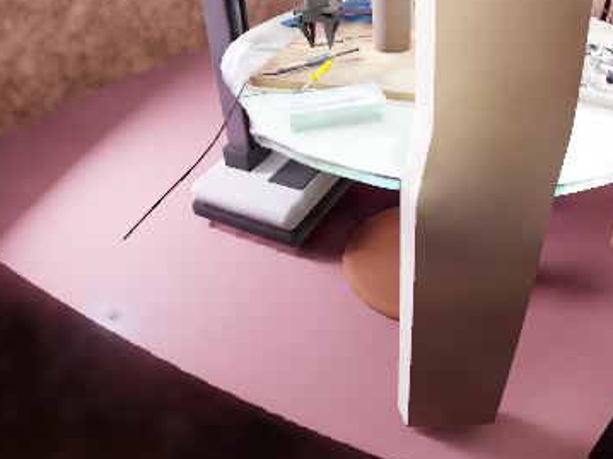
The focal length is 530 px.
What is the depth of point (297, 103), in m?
1.077
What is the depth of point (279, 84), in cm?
124.1
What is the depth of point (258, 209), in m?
1.826
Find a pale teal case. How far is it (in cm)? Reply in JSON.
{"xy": [350, 101], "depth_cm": 107.1}
